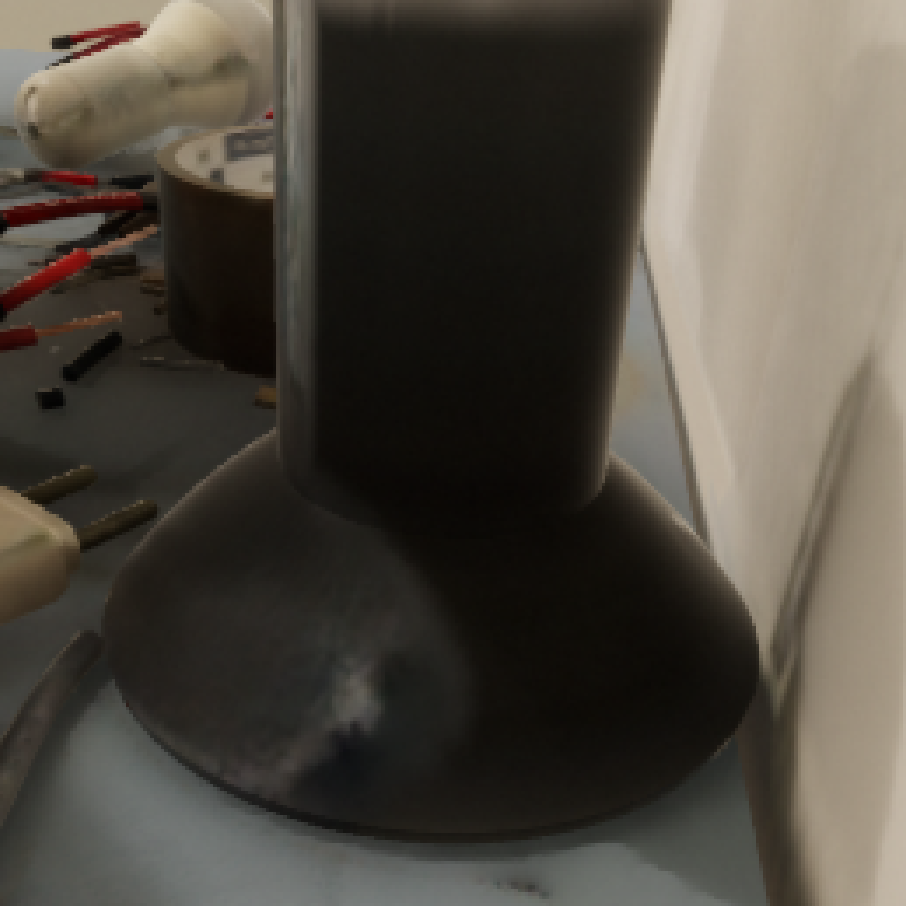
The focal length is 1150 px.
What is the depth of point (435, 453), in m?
0.160
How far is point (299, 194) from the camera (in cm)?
15.2
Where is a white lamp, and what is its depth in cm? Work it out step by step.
Location: (96, 103)
Endpoints: (17, 135), (167, 82)
Size in the image = sqrt((167 - 17)**2 + (135 - 82)**2) = 159 px
Real size ~ 6.4 cm
Distance = focal length * real size / size in the image = 1150 * 6.4 / 159 = 46.3 cm
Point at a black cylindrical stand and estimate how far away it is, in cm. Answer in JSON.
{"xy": [487, 666], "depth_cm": 16.3}
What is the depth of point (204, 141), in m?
0.317
